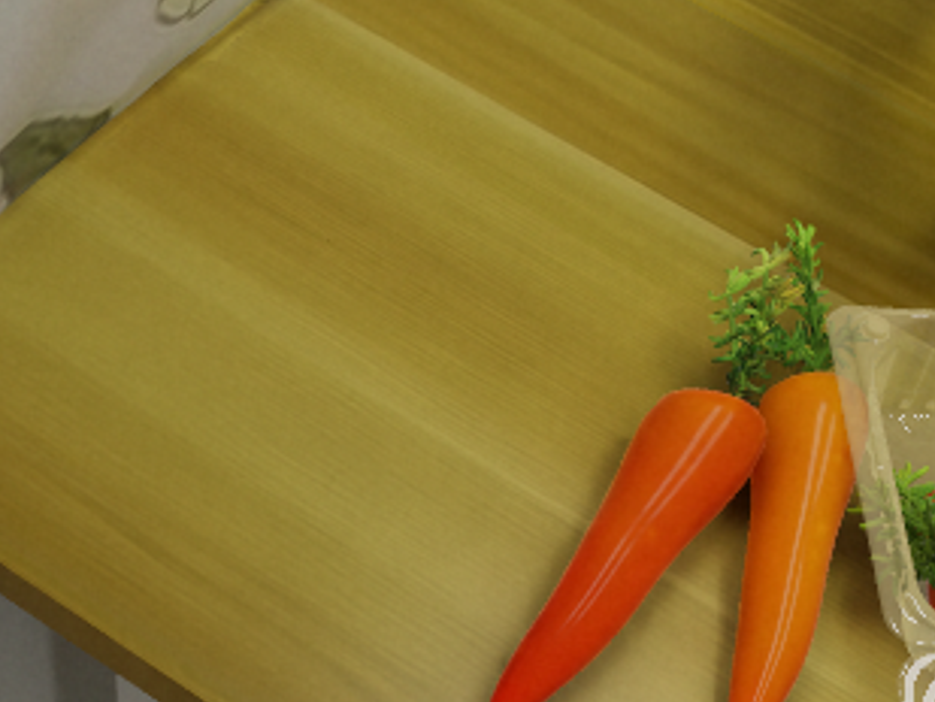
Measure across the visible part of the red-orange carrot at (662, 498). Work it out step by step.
True size ≈ 3.6 cm
Endpoints: (617, 474), (707, 523)
Apparent size = sqrt((707 - 617)^2 + (523 - 474)^2) = 102 px
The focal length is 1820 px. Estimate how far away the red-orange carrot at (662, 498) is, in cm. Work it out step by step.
Distance = focal length * true size / apparent size = 1820 * 3.6 / 102 = 64.2 cm
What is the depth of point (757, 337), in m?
0.681
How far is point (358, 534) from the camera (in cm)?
64.2
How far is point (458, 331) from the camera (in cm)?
70.9
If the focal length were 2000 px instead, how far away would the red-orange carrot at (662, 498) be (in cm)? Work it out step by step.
Distance = focal length * true size / apparent size = 2000 * 3.6 / 102 = 70.6 cm
